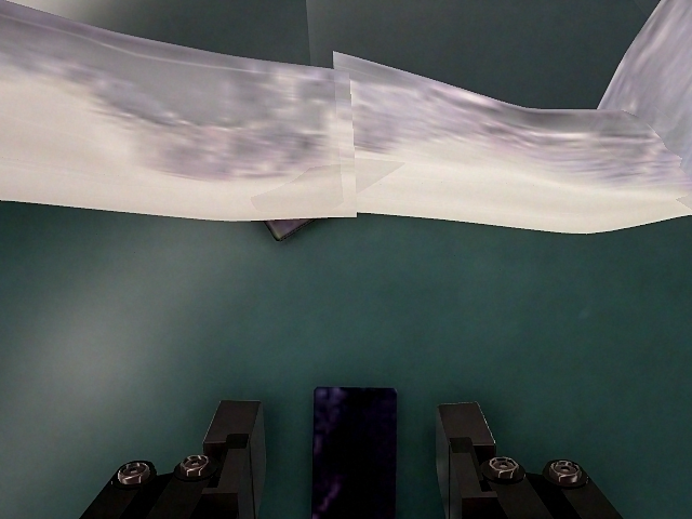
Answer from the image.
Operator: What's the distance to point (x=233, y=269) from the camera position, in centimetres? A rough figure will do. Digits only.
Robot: 16
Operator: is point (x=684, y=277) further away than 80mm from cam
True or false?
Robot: True
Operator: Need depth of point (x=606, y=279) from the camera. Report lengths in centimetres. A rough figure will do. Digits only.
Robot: 16
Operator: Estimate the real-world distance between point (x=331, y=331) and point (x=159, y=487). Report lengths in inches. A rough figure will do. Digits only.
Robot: 2
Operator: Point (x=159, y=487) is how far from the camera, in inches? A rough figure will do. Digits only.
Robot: 5
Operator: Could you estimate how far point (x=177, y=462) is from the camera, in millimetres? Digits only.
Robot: 161
